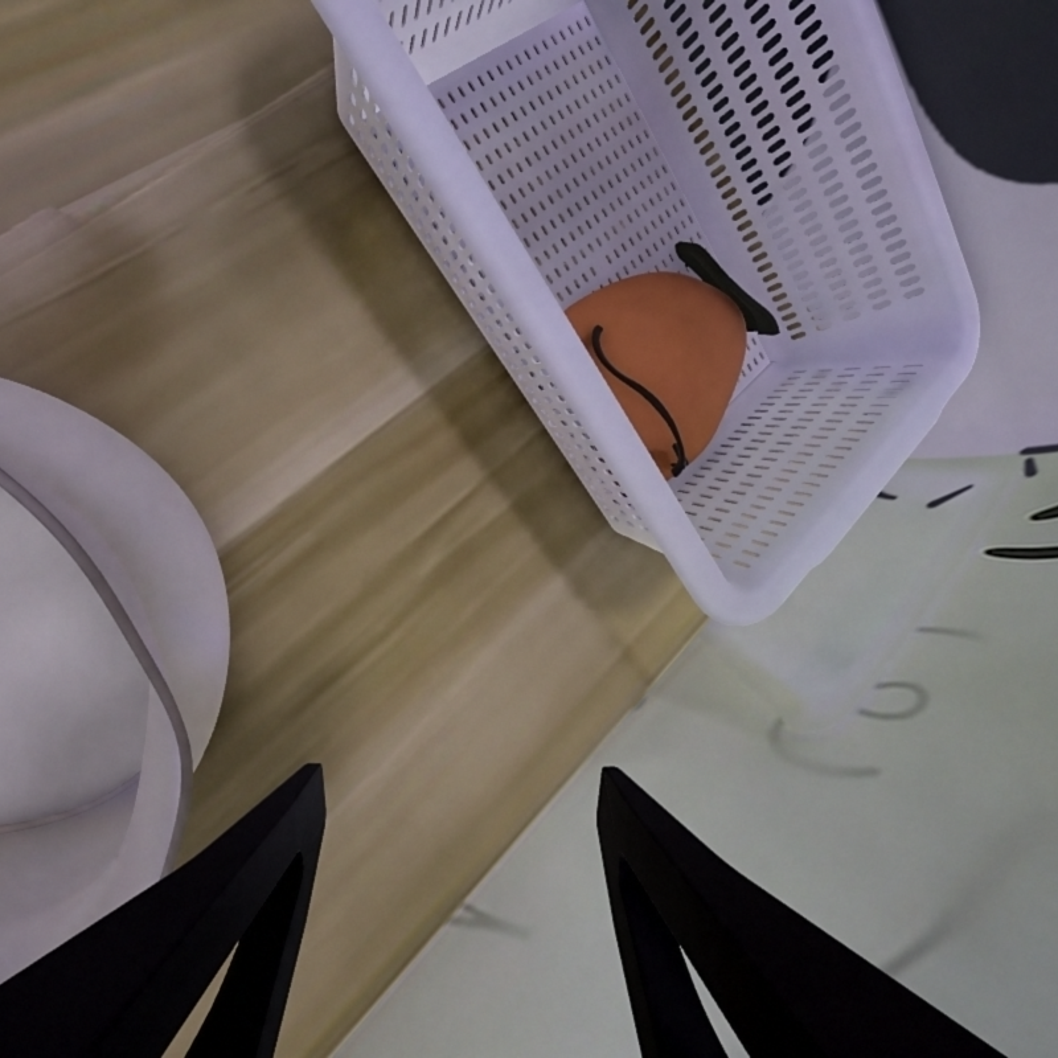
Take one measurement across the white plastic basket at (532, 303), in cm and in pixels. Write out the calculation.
Real size ~ 25.2 cm
Edges: (488, 342), (897, 69)
Size in pixels = sqrt((897 - 488)**2 + (342 - 69)**2) = 492 px
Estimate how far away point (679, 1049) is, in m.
0.074
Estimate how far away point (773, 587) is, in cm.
25.6
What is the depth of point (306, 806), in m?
0.091
